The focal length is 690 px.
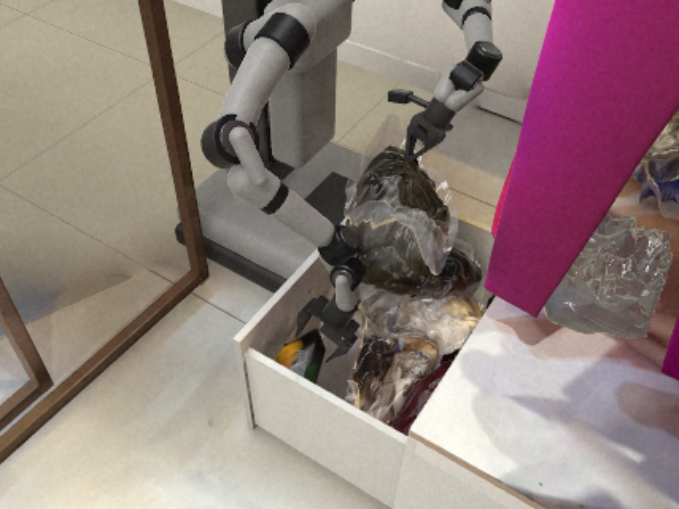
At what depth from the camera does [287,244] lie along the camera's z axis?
66.66 inches

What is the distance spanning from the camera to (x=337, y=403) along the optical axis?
1.275m

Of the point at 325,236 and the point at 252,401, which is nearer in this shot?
the point at 325,236

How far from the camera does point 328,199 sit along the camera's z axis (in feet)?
5.894

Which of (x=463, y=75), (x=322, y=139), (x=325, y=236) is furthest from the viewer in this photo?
(x=322, y=139)

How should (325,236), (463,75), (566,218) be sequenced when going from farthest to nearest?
(463,75) > (325,236) > (566,218)

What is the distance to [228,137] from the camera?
1175mm

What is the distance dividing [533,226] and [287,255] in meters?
0.760

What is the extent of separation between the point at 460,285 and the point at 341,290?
0.358 m

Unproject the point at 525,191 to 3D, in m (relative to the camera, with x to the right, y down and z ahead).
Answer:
(0.268, -0.091, 1.009)

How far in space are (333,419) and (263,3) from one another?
864 mm

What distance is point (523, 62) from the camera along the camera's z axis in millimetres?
2254

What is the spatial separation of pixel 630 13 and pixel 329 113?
0.960 m

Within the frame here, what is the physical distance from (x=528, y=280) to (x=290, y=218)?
0.426 meters

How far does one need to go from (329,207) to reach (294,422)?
589 millimetres

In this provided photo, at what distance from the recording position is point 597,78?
84.6 cm

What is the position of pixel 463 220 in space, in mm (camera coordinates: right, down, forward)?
(288, -79, 1619)

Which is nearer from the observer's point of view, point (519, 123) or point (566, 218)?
point (566, 218)

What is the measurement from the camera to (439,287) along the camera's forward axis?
153.4cm

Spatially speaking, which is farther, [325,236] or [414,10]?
[414,10]

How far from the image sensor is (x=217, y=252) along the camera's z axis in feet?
5.907

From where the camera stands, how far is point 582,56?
2.760 ft

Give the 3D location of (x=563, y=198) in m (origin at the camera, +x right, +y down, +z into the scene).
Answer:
(0.313, -0.079, 0.979)
